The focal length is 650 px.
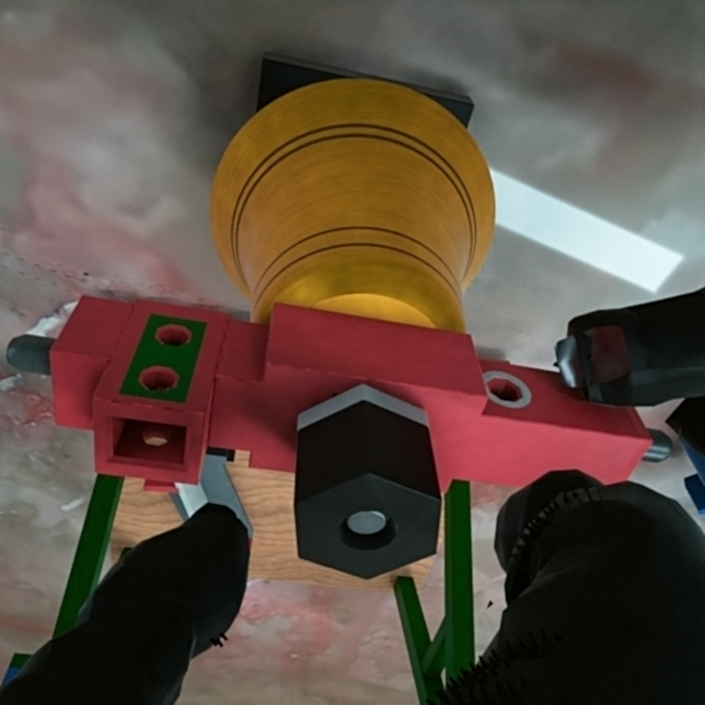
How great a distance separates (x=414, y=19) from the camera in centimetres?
22.6

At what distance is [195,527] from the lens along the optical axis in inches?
4.14

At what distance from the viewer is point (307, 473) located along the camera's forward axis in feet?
0.383

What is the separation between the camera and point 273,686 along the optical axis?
0.509m

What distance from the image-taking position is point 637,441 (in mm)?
140

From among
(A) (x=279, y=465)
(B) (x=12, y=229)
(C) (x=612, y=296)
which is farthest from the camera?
(C) (x=612, y=296)

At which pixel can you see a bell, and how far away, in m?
(371, 168), 0.172 m

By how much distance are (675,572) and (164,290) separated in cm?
26.2

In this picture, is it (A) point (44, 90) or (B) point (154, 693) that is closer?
(B) point (154, 693)

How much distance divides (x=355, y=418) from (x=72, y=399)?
57 millimetres

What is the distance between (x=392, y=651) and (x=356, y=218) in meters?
0.411

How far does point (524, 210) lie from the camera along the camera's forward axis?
27.0 centimetres

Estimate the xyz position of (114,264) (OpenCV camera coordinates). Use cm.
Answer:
(-10.4, -3.8, 28.4)

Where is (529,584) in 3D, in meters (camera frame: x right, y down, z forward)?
(0.025, 0.033, 0.093)

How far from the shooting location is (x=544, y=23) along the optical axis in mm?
227

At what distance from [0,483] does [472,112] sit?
0.318 meters

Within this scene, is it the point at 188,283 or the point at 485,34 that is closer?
the point at 485,34

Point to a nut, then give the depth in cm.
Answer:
(368, 437), 11.6 cm

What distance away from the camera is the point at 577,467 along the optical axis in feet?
0.476
